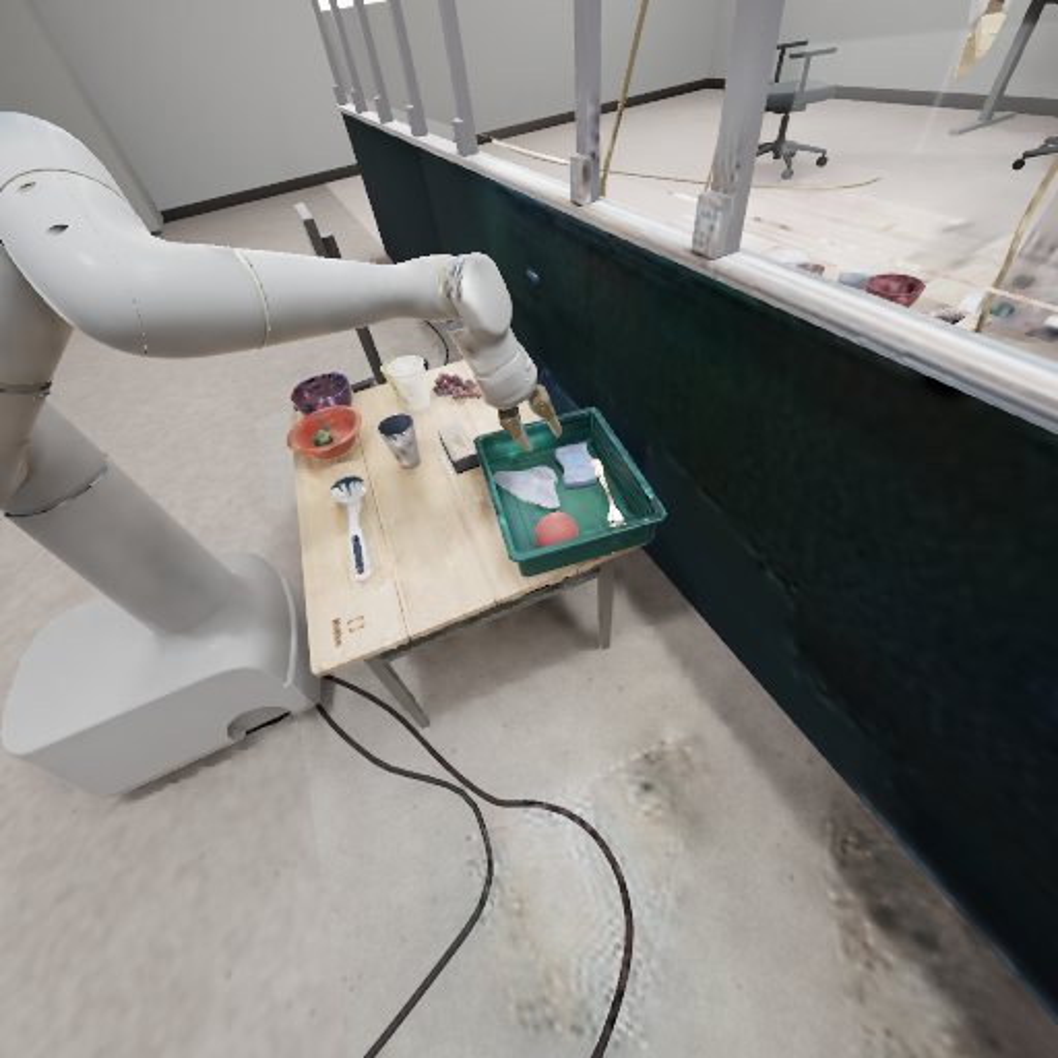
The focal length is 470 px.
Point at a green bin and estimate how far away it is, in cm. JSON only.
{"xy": [592, 424], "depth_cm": 98.3}
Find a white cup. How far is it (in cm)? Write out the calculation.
Position in the image: (412, 366)
Edges: (403, 357), (414, 411)
Size in the image = sqrt((414 - 403)^2 + (411 - 357)^2) = 55 px
Real size: about 12.8 cm
Distance = focal length * real size / size in the image = 470 * 12.8 / 55 = 109.4 cm
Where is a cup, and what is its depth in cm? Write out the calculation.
Position in the image: (391, 430)
Edges: (393, 415), (405, 468)
Size in the image = sqrt((405 - 393)^2 + (468 - 415)^2) = 54 px
Real size: about 11.3 cm
Distance = focal length * real size / size in the image = 470 * 11.3 / 54 = 98.4 cm
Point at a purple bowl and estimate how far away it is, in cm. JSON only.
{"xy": [317, 399], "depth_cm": 122.8}
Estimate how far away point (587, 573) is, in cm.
93.6
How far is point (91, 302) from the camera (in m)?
0.362
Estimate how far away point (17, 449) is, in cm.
54.1
